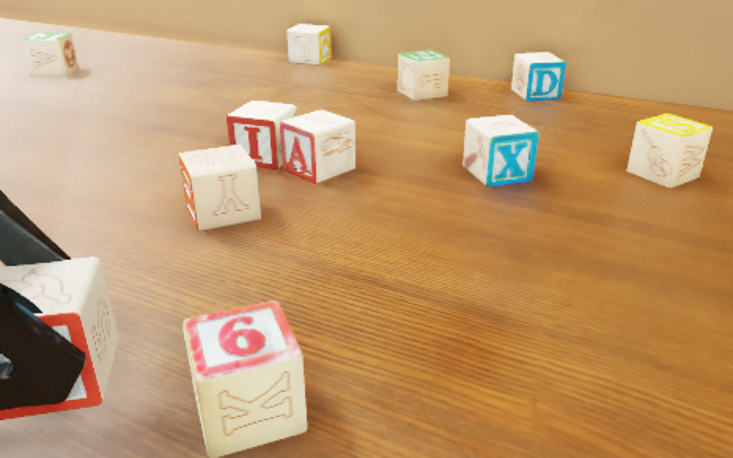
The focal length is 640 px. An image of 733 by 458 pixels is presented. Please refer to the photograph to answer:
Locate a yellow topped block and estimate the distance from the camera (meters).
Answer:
(678, 153), 0.337 meters

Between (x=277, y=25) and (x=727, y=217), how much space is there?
0.446 m

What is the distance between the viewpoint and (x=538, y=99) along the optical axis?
0.491 metres

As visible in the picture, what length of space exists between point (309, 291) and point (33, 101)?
337 millimetres

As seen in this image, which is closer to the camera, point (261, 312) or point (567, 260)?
point (261, 312)

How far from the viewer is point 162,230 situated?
306 millimetres

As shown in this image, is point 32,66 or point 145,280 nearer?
point 145,280

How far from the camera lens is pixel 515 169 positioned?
34.9 cm

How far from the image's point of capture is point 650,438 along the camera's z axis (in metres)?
0.187

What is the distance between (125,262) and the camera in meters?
0.280

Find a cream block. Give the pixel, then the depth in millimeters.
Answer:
[252, 389], 177 millimeters

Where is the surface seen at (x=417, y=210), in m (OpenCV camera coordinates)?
(0.026, -0.010, 0.324)

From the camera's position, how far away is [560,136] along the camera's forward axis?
0.422 m

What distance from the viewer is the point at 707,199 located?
1.099ft

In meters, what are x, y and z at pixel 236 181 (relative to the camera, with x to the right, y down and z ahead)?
(-0.060, -0.022, 0.300)

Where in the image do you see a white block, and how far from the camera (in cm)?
(315, 41), 57.3 cm

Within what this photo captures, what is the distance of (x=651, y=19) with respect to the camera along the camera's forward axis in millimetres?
476

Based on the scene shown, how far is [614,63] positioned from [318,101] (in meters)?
0.235

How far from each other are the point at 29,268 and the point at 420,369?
0.123 m

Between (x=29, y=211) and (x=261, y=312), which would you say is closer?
(x=261, y=312)
